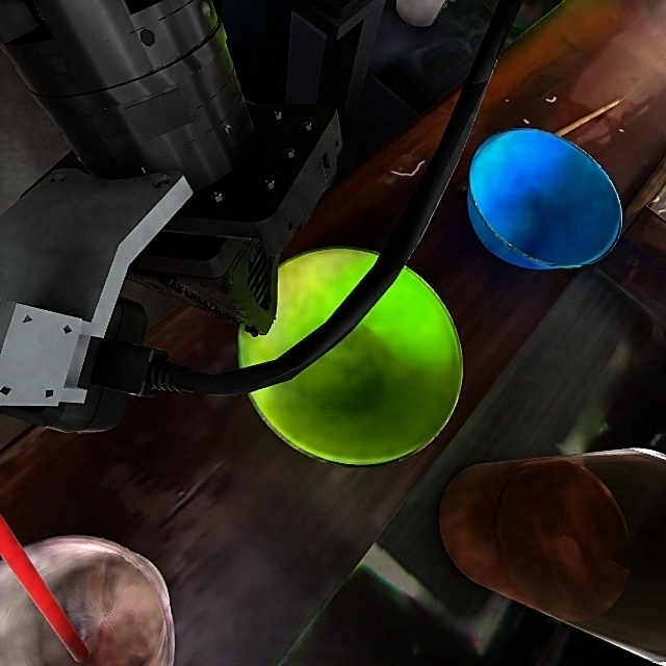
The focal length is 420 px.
d_depth(the blue bowl at (539, 211), the surface at (230, 152)) (cm): 22.2
d_depth(the surface at (454, 404), the surface at (420, 208)) (cm): 12.2
d_depth(the surface at (361, 28), the surface at (168, 362)) (cm): 34.2
d_depth(the surface at (42, 235), the surface at (44, 378)) (cm): 2.9
d(the blue bowl at (539, 211), the surface at (44, 378)) (cm): 37.1
point-to-point distance the surface at (230, 152)–the surface at (42, 235) (cm): 5.9
real distance the surface at (454, 404) to the surface at (420, 208) (cm): 14.5
